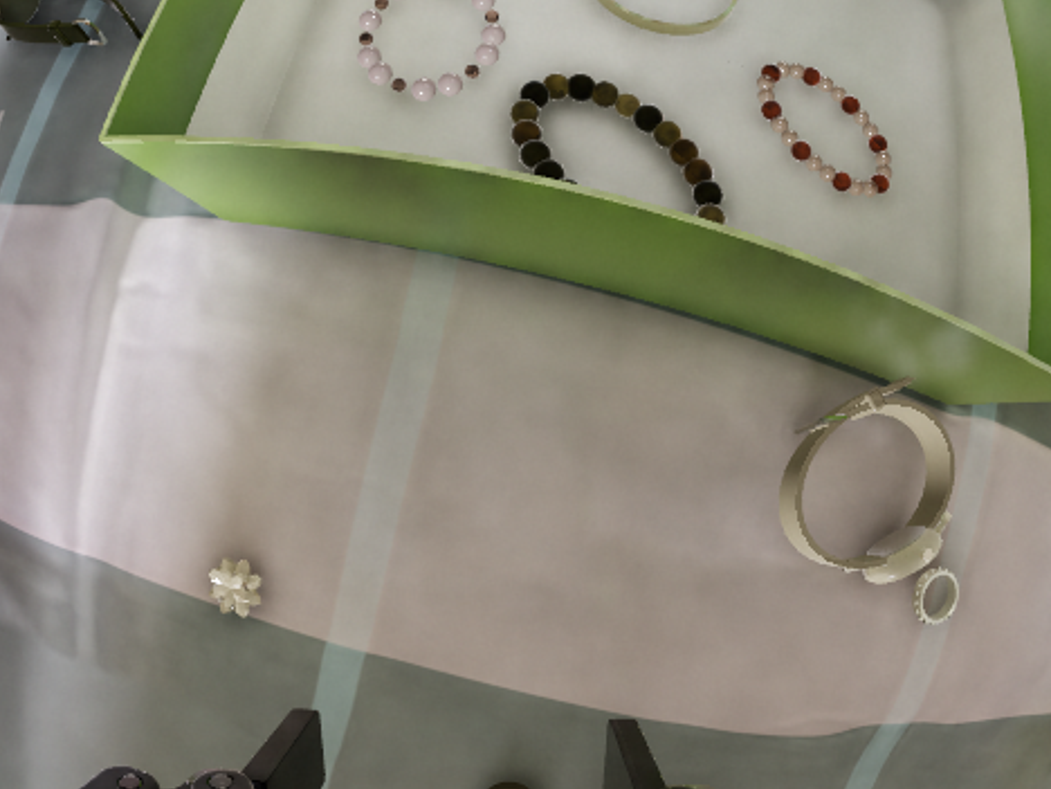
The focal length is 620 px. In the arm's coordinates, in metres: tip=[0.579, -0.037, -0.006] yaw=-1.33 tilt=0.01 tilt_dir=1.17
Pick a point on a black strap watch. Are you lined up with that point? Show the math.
Black strap watch: pixel (23, 5)
Going straight down, the gripper lands at: (475, 674)
Error right in the image ≈ -0.225 m
Error up in the image ≈ 0.299 m
Image right, in the arm's axes = (cos(yaw), sin(yaw)) = (cos(-1.33), sin(-1.33)) = (0.238, -0.971)
Image up, in the arm's axes = (-sin(yaw), cos(yaw)) = (0.971, 0.238)
Move = error right × image right + error up × image up = -0.225 × (0.238, -0.971) + 0.299 × (0.971, 0.238) = (0.237, 0.290) m
New position = tip + move = (0.579, -0.037) + (0.237, 0.290) = (0.816, 0.253) m
Length of the move = √(0.237² + 0.290²) = 0.375 m
Lined up (within 0.02 m)? 0.375 ≥ 0.02, so no
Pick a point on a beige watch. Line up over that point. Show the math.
Beige watch: pixel (912, 538)
Going straight down, the gripper lands at: (475, 674)
Error right in the image ≈ 0.142 m
Error up in the image ≈ 0.050 m
Image right, in the arm's axes = (cos(yaw), sin(yaw)) = (cos(-1.33), sin(-1.33)) = (0.238, -0.971)
Image up, in the arm's axes = (-sin(yaw), cos(yaw)) = (0.971, 0.238)
Move = error right × image right + error up × image up = 0.142 × (0.238, -0.971) + 0.050 × (0.971, 0.238) = (0.082, -0.126) m
New position = tip + move = (0.579, -0.037) + (0.082, -0.126) = (0.661, -0.163) m
Length of the move = √(0.082² + (-0.126)²) = 0.150 m
Lined up already (within 0.02 m)? 0.150 ≥ 0.02, so no
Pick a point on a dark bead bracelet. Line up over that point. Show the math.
Dark bead bracelet: pixel (576, 88)
Going straight down, the gripper lands at: (475, 674)
Error right in the image ≈ 0.033 m
Error up in the image ≈ 0.196 m
Image right, in the arm's axes = (cos(yaw), sin(yaw)) = (cos(-1.33), sin(-1.33)) = (0.238, -0.971)
Image up, in the arm's axes = (-sin(yaw), cos(yaw)) = (0.971, 0.238)
Move = error right × image right + error up × image up = 0.033 × (0.238, -0.971) + 0.196 × (0.971, 0.238) = (0.198, 0.015) m
New position = tip + move = (0.579, -0.037) + (0.198, 0.015) = (0.777, -0.022) m
Length of the move = √(0.198² + 0.015²) = 0.199 m
Lined up already (within 0.02 m)? 0.199 ≥ 0.02, so no
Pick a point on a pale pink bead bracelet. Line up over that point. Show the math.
Pale pink bead bracelet: pixel (380, 70)
Going straight down, the gripper lands at: (475, 674)
Error right in the image ≈ -0.033 m
Error up in the image ≈ 0.206 m
Image right, in the arm's axes = (cos(yaw), sin(yaw)) = (cos(-1.33), sin(-1.33)) = (0.238, -0.971)
Image up, in the arm's axes = (-sin(yaw), cos(yaw)) = (0.971, 0.238)
Move = error right × image right + error up × image up = -0.033 × (0.238, -0.971) + 0.206 × (0.971, 0.238) = (0.192, 0.081) m
New position = tip + move = (0.579, -0.037) + (0.192, 0.081) = (0.771, 0.044) m
Length of the move = √(0.192² + 0.081²) = 0.208 m
Lined up already (within 0.02 m)? 0.208 ≥ 0.02, so no
